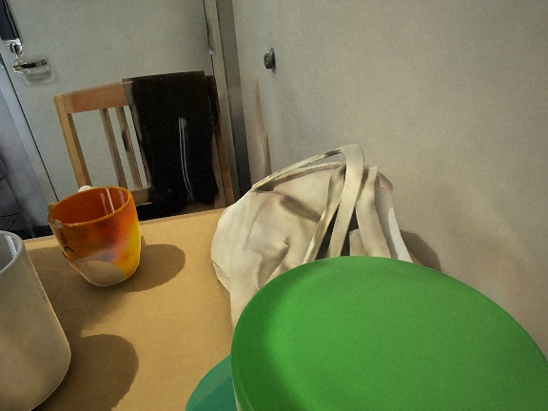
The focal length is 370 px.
Estimate how far from the lens the orange mug at pixel (94, 215) is. Use centimeters. Roughly is fine. Leave out the unit. -> 42
Looking at this photo, what's the depth of the spot at (68, 381)? Use centimeters. Roughly is fine. Leave out the unit. -> 30
Range to the spot at (525, 233)? Use centimeters. Roughly is fine. Leave out the unit. -> 27
For the spot at (519, 318) and the spot at (200, 320), whose distance to the camera is larger? -> spot at (200, 320)
Range to the spot at (199, 138)? Use centimeters. Roughly is fine. Leave out the unit. -> 107
Guess how far the spot at (180, 81) is from the lens. Use centimeters. Roughly is fine. Leave out the unit. -> 103
Please report the distance between the lens and the spot at (83, 91). Use centimeters. Roughly is fine. Leave out the unit. -> 99
